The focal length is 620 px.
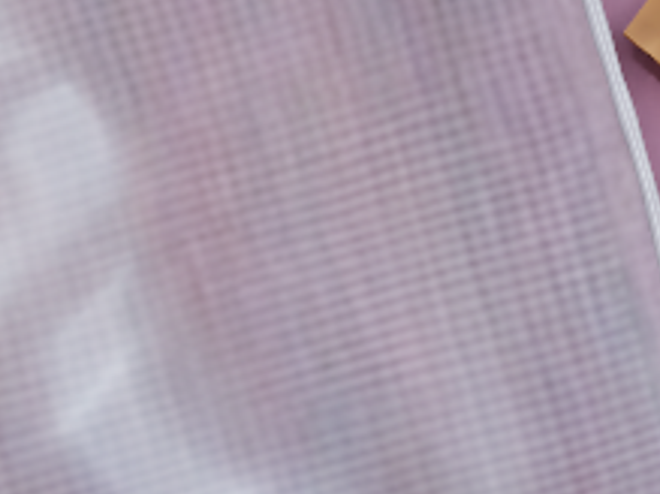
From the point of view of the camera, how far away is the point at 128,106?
0.415 ft

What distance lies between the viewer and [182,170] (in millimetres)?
125

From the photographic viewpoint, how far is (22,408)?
0.376ft

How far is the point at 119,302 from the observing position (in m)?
0.119

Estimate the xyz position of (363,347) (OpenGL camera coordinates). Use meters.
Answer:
(0.007, -0.020, -0.118)

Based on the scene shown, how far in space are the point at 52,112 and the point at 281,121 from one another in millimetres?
43

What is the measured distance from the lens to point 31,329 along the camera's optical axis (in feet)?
0.390

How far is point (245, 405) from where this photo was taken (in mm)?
116

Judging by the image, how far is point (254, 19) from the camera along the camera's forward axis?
0.420 feet

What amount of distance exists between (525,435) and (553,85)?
0.066 m

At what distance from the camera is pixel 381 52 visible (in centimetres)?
12.7

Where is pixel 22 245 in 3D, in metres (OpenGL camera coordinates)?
(-0.059, -0.001, -0.123)

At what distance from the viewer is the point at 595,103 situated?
0.402ft

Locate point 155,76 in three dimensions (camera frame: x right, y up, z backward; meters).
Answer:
(-0.033, 0.031, -0.127)
